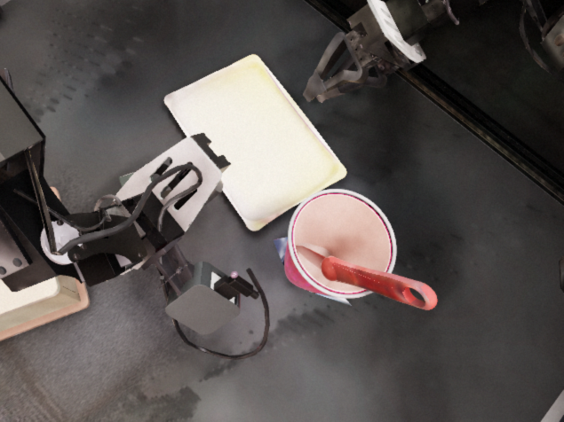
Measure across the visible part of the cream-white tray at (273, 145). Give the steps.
Physical span ≈ 20.3 cm
Edges: (213, 72), (299, 203)
Span in the image = √((299 − 213)² + (203 − 72)²) = 157 px
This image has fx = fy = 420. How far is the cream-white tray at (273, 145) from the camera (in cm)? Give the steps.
Depth = focal length × physical span / span in the image = 420 × 20.3 / 157 = 54.3 cm
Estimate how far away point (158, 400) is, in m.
0.422
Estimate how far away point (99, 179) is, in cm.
49.6
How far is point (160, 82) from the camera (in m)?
0.543
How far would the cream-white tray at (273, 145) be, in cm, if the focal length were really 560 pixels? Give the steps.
Depth = focal length × physical span / span in the image = 560 × 20.3 / 157 = 72.4 cm
